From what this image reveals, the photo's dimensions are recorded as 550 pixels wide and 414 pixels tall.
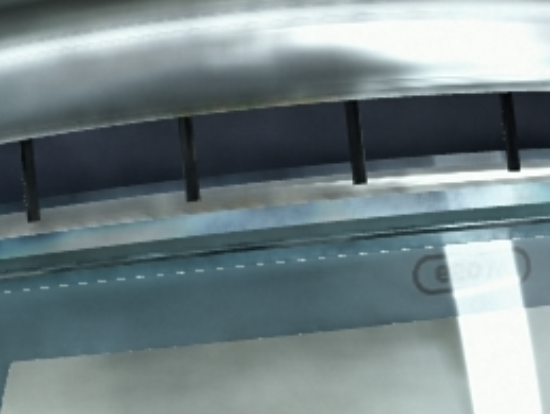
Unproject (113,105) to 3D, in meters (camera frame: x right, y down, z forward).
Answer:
(-0.014, -0.009, 0.054)

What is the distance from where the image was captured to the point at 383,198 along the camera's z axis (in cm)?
13.4

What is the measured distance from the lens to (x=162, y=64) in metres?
0.054

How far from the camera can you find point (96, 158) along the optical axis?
13.4cm

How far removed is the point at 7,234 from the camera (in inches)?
3.14

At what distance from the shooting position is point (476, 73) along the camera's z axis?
0.055 m

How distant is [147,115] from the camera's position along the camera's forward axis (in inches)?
2.15

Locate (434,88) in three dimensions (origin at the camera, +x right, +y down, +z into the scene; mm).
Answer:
(14, -10, 55)

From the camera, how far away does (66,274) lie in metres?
0.133

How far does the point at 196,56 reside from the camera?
0.054m

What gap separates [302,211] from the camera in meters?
0.133
